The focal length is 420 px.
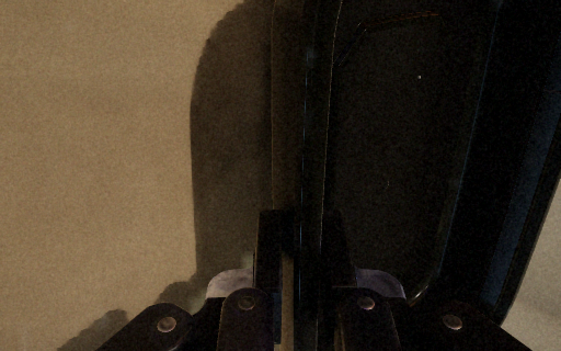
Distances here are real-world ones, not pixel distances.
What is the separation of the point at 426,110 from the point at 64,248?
146 millimetres

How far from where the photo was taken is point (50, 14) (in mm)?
77

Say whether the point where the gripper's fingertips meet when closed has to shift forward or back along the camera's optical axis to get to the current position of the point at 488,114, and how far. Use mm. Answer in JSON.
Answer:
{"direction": "forward", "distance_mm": 56}

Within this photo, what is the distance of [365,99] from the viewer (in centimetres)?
15.3

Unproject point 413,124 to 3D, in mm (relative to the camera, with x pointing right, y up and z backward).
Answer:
(56, 22, -176)

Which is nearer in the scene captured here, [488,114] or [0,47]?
[0,47]

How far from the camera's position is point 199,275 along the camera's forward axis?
14.7 centimetres

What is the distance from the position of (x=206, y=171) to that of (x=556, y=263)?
0.814 meters

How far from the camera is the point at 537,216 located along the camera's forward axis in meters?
0.202

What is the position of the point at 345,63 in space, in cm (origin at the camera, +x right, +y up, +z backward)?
(2.2, 3.8, -14.0)

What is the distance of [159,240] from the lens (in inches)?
4.85

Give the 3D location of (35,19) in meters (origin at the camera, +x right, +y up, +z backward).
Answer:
(-0.044, 0.028, -0.075)

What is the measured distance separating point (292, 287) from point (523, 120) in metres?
0.130

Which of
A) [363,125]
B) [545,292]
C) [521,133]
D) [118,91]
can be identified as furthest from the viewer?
[545,292]

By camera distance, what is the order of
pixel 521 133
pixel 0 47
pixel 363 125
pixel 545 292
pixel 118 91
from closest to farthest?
pixel 0 47
pixel 118 91
pixel 363 125
pixel 521 133
pixel 545 292

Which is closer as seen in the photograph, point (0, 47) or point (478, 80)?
point (0, 47)

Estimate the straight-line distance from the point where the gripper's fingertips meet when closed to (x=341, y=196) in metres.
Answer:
0.033

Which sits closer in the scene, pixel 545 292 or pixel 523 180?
pixel 523 180

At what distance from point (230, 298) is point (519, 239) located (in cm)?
17.3

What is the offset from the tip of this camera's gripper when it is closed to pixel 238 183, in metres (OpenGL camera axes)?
(-0.021, 0.017, -0.003)

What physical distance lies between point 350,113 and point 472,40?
2.97 inches

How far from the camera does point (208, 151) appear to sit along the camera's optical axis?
0.413 ft

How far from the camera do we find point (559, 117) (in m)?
0.178

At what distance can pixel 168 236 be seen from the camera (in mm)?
125

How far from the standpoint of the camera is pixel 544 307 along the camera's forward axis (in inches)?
29.67

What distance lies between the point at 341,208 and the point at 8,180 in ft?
0.390

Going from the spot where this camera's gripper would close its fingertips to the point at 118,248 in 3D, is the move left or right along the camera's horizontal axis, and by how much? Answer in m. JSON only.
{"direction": "left", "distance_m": 0.050}
